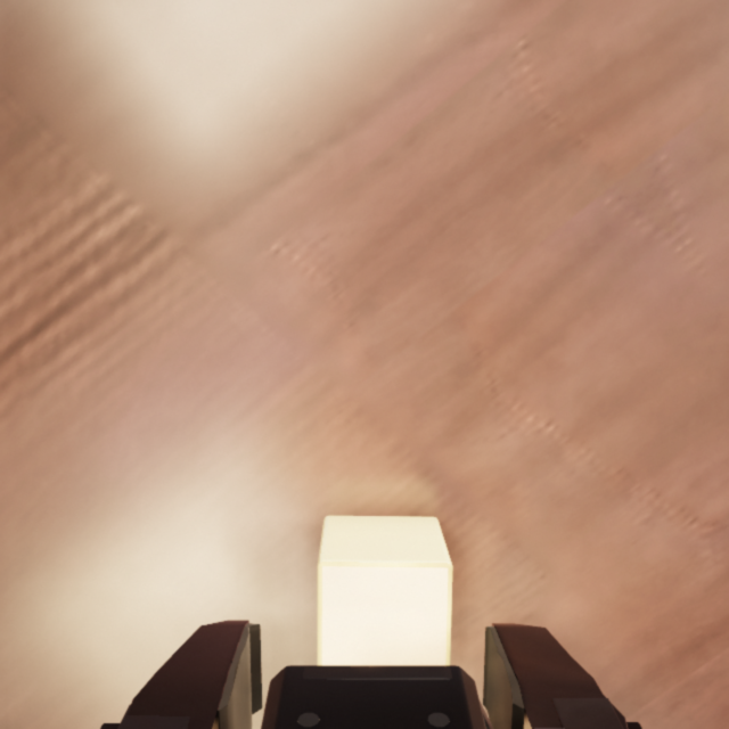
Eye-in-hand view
The camera is separated from the point at (621, 378) by 188 mm.
The point at (638, 664) and the point at (196, 423) sit about 126 mm from each other.
The picture puts the point at (400, 100) at a depth of 177 mm.
The depth at the point at (638, 664) is 200 mm.
